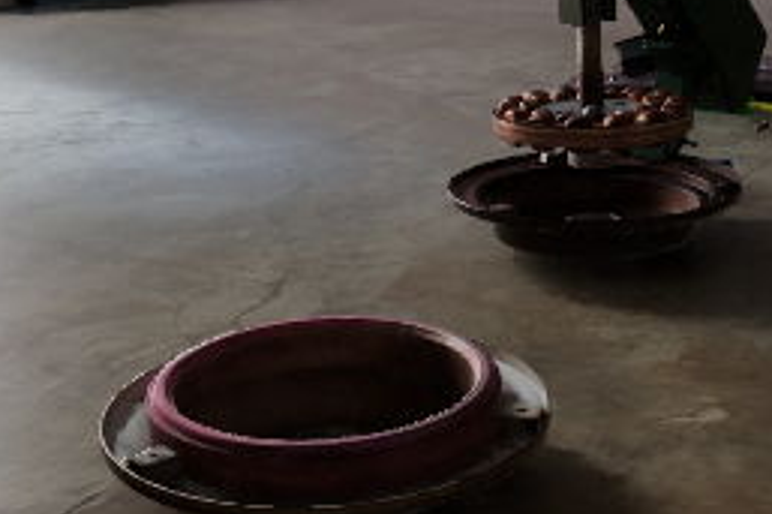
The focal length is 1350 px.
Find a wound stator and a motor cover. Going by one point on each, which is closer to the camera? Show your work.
Wound stator: at (593, 133), depth: about 83.2 cm
Motor cover: at (313, 416), depth: about 64.5 cm
Compare the depths: 64.5 < 83.2
Closer: motor cover
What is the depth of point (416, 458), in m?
0.518
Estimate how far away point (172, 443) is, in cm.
53.9
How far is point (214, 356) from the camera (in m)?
0.626
